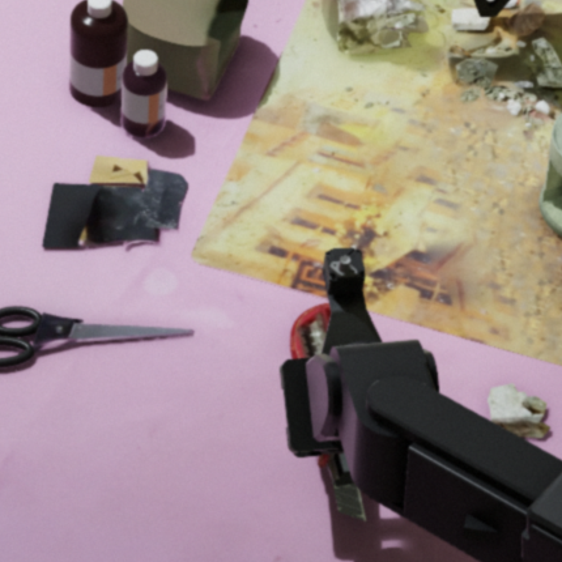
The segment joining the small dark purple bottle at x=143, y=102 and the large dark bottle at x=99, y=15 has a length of 0.08 m.
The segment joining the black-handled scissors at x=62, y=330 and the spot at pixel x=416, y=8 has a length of 0.43 m.
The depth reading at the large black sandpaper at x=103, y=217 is 2.34 m.
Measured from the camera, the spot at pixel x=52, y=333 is 2.25 m away.
